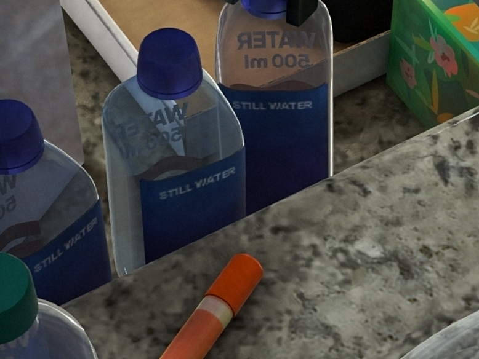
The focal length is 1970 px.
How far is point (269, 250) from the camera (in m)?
0.924
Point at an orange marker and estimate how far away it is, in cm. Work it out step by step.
Position in the image: (195, 327)
Edge pixels: (184, 324), (212, 344)
Span in pixels = sqrt((212 - 184)^2 + (344 - 324)^2) = 34 px
Real span ≈ 1.5 cm
Depth = focal length * real span / span in pixels = 1970 * 1.5 / 34 = 86.9 cm
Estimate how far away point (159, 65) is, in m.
0.916
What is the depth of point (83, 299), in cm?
90.9
